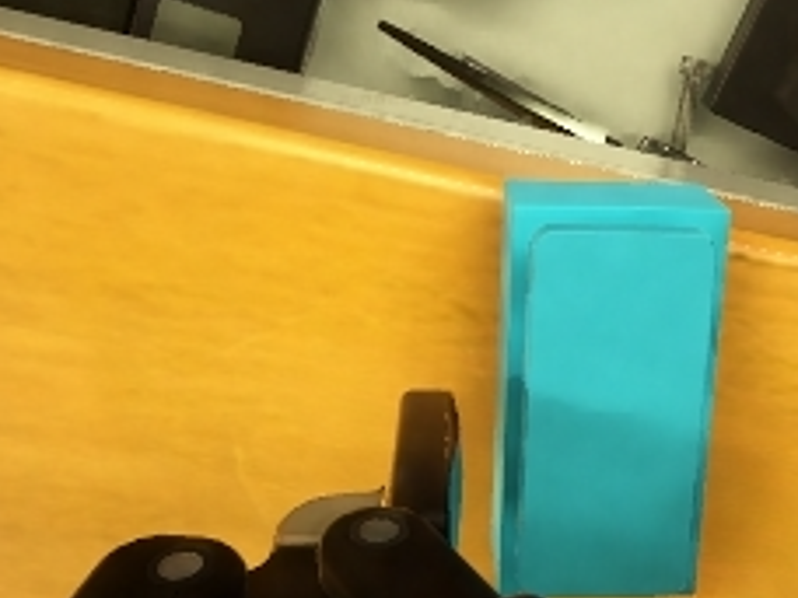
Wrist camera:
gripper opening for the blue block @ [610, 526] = 3.3 cm
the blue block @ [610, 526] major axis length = 6.4 cm
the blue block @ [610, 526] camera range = 17.5 cm
